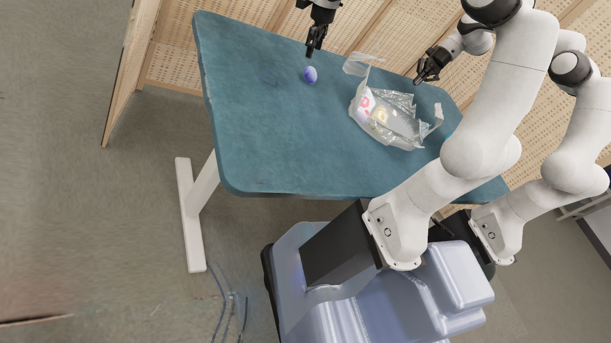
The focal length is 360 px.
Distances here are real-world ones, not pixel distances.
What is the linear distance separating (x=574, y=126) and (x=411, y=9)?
108.3 cm

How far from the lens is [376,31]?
191.1 centimetres

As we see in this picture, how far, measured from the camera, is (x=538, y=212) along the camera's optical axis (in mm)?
1146

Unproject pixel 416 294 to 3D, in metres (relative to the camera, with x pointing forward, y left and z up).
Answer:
(1.069, -0.332, -0.366)

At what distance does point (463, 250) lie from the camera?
3.701ft

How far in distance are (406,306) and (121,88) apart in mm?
1288

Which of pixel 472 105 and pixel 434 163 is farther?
pixel 434 163

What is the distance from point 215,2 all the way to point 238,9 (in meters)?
0.10

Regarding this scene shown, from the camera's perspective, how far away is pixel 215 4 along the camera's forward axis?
155.0 centimetres

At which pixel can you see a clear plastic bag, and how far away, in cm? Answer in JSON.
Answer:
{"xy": [402, 125], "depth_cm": 145.3}

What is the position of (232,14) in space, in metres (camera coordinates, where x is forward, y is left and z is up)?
(1.603, 0.327, 0.705)

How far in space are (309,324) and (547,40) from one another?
1.01m

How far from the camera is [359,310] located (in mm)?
1249

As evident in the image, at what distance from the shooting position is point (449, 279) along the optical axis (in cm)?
102.2

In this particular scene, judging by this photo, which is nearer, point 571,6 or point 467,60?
point 571,6

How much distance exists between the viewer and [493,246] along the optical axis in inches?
48.06

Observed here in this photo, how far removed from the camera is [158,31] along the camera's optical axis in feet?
5.23

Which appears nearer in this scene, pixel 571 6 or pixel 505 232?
pixel 505 232
